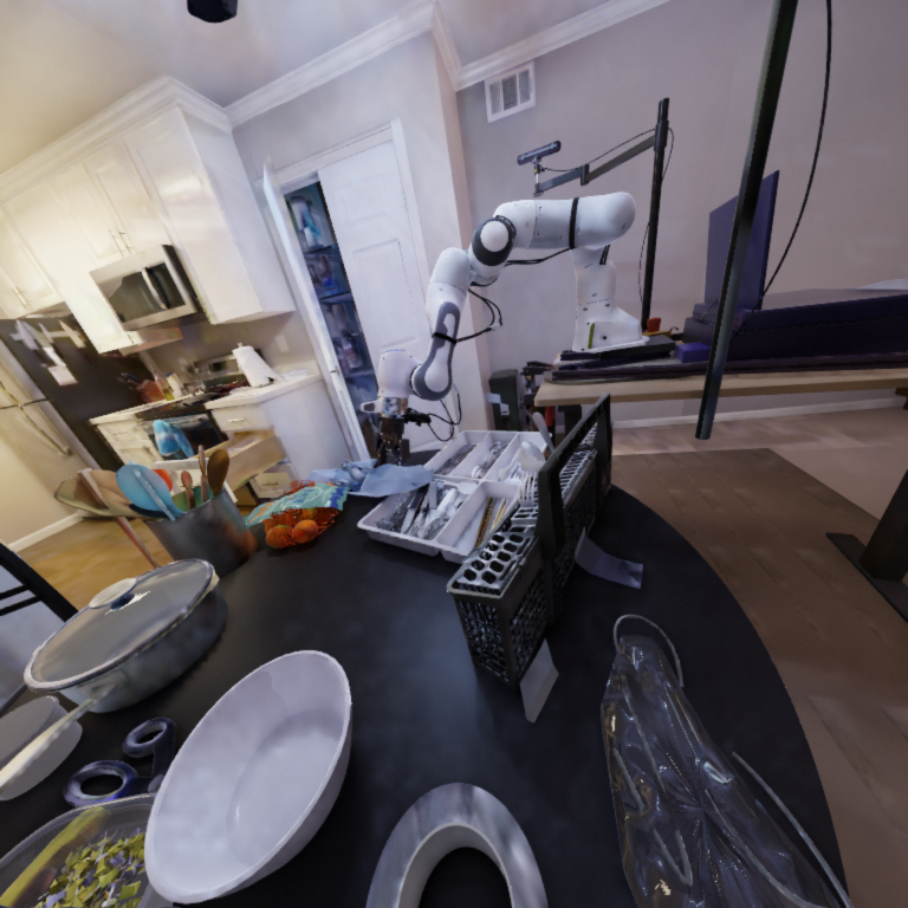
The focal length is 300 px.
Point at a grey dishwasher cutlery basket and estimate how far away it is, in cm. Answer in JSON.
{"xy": [521, 562], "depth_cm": 30.1}
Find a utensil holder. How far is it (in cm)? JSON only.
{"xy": [200, 525], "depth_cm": 56.3}
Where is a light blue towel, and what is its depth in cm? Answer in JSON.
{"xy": [368, 485], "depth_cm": 72.2}
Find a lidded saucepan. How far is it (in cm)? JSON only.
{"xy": [141, 598], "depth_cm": 43.2}
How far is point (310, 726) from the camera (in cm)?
33.8
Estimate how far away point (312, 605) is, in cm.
50.0
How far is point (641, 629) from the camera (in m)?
0.37
